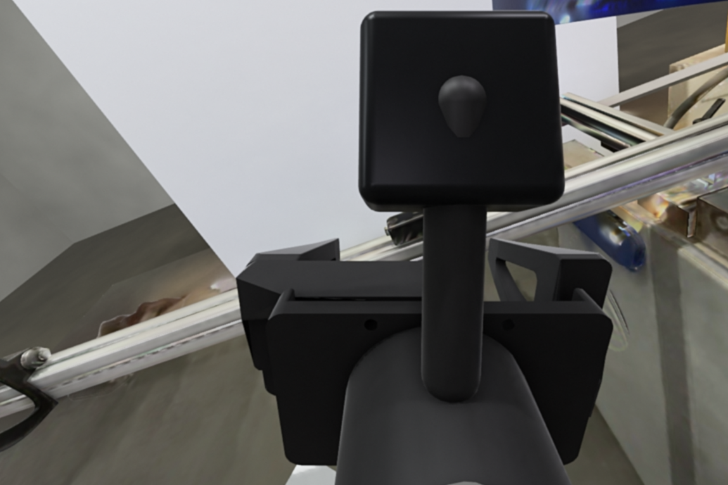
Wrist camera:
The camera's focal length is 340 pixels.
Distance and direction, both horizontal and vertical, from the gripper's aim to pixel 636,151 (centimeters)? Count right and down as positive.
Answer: [25.1, -2.1]
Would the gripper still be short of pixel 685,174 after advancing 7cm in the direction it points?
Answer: Yes.
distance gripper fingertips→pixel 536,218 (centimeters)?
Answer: 22.9
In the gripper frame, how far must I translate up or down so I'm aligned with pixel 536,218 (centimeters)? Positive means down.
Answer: 5.1
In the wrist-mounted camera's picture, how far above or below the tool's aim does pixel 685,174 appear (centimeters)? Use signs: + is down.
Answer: -0.2
